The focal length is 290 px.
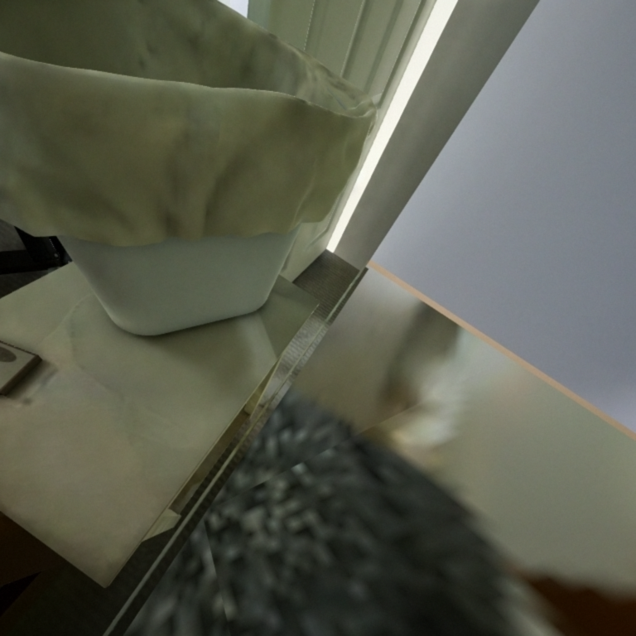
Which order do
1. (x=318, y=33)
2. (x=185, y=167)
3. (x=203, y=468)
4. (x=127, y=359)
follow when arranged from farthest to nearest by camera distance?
(x=203, y=468)
(x=318, y=33)
(x=127, y=359)
(x=185, y=167)

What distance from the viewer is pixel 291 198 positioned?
0.231 meters

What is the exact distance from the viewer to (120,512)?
10.42 inches

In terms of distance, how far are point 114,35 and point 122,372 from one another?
318 mm

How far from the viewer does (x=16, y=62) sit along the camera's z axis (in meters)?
0.120

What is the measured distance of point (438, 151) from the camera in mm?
1071

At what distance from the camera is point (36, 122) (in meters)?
0.134

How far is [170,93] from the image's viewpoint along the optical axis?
149 millimetres

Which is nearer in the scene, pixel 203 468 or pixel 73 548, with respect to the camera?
pixel 73 548

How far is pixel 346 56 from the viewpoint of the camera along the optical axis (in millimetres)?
610

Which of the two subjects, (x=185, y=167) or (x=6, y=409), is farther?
(x=6, y=409)

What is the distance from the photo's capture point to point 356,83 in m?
0.710

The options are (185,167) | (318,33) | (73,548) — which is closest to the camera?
(185,167)

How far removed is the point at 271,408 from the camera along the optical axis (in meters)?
1.037

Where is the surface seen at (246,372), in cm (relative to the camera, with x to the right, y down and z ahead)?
(-9.5, 7.2, 37.6)

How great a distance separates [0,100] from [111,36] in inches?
7.14

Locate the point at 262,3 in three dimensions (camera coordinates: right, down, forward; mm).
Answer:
(-72, -413, 375)

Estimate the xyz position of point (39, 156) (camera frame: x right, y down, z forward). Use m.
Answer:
(-0.141, -0.082, 0.144)

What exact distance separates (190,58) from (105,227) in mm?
210

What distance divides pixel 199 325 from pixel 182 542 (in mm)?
733

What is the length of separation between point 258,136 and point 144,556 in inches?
39.33

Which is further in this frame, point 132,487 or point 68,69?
point 132,487

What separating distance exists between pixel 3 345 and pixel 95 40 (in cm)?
30.1
